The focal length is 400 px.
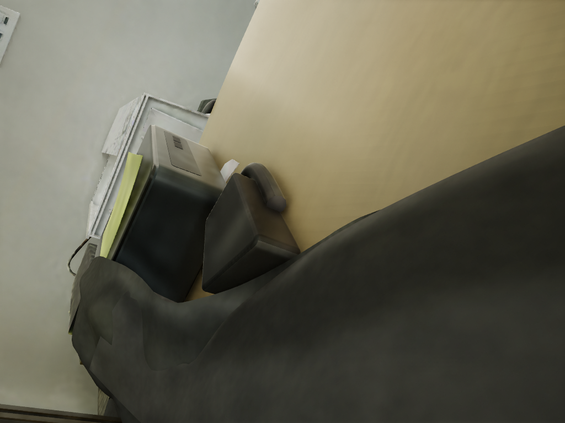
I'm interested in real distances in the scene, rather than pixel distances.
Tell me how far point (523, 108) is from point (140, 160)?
7.28 inches

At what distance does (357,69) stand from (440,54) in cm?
4.6

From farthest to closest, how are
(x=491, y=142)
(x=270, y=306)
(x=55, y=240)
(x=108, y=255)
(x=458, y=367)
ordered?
(x=55, y=240), (x=108, y=255), (x=270, y=306), (x=491, y=142), (x=458, y=367)

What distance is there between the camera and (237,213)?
0.539 ft

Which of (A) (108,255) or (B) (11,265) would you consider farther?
(B) (11,265)

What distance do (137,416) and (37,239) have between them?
1279mm

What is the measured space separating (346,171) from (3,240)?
1.379 metres

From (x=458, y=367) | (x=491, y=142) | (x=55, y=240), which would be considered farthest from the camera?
(x=55, y=240)

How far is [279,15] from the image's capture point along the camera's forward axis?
29.0 centimetres

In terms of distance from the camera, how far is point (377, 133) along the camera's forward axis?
5.33 inches

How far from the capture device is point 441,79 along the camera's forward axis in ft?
0.385

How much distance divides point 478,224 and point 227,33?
1.387 meters

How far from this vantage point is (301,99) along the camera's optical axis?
20.1 centimetres

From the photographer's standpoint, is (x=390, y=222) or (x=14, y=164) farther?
(x=14, y=164)

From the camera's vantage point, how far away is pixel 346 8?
193 millimetres

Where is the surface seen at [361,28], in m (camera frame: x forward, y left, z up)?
(0.172, -0.034, 0.079)

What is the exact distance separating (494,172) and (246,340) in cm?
9.2

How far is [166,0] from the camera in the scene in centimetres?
122.7

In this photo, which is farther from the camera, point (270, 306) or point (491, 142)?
point (270, 306)

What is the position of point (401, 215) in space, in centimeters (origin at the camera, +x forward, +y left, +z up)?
(9.9, -2.9, -0.1)

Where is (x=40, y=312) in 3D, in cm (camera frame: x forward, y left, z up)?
(129.8, 78.3, -32.7)

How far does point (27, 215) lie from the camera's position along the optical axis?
4.005 feet

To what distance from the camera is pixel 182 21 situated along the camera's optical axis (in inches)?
49.48
